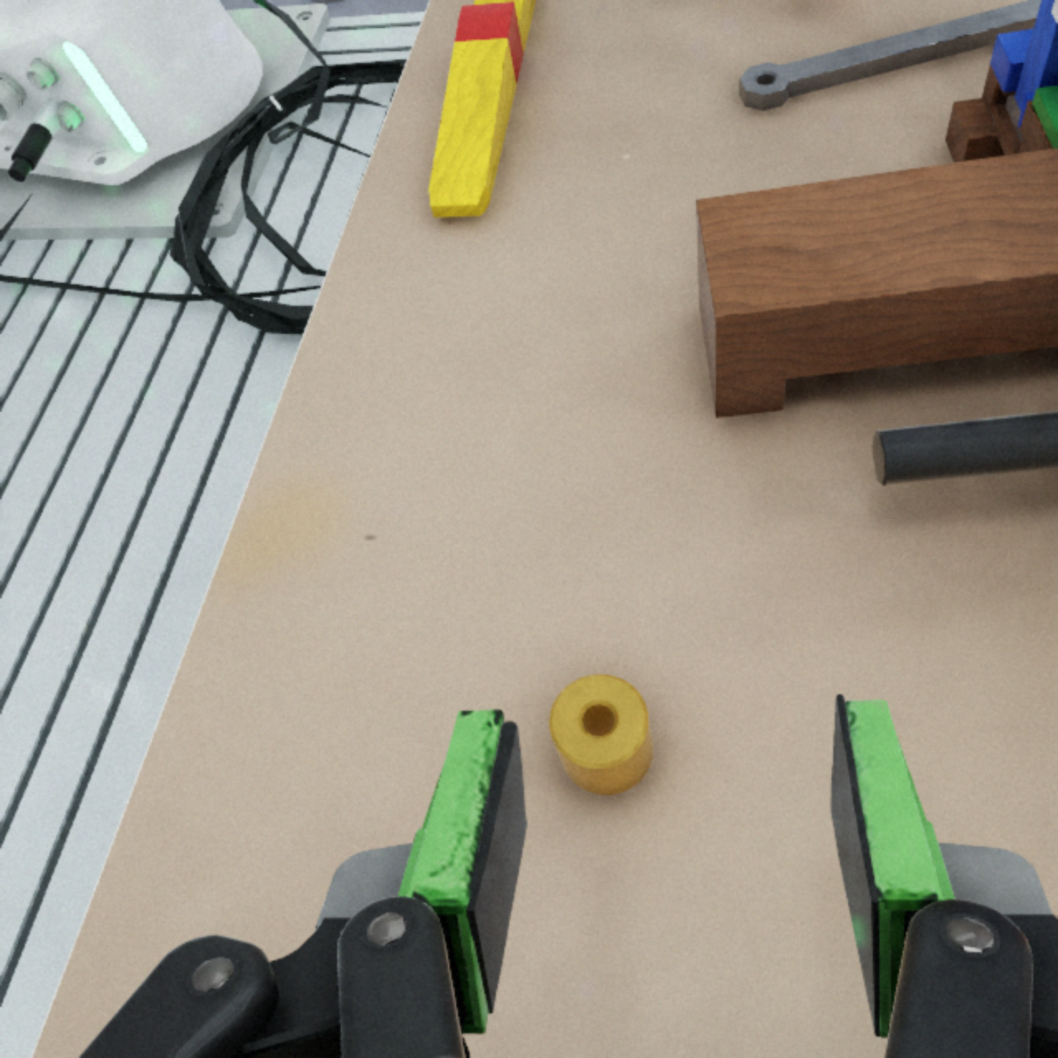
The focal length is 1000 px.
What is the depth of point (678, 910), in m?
0.255
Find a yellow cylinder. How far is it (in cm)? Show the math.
Position in the image: (592, 761)
Endpoints: (583, 676), (622, 791)
Size in pixels = sqrt((622 - 583)^2 + (791 - 676)^2) = 121 px
Real size ≈ 3.3 cm
Distance = focal length * real size / size in pixels = 1000 * 3.3 / 121 = 27.3 cm
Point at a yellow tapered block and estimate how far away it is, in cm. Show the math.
Position in the image: (500, 57)
Endpoints: (444, 100), (509, 114)
Size in pixels = sqrt((509 - 444)^2 + (114 - 100)^2) = 66 px
Real size ≈ 2.8 cm
Distance = focal length * real size / size in pixels = 1000 * 2.8 / 66 = 42.4 cm
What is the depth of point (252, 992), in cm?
10.7
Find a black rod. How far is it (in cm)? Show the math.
Position in the image: (893, 450)
Endpoints: (963, 421), (969, 477)
Size in pixels = sqrt((969 - 963)^2 + (477 - 421)^2) = 56 px
Real size ≈ 1.5 cm
Distance = focal length * real size / size in pixels = 1000 * 1.5 / 56 = 26.8 cm
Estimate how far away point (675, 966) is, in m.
0.248
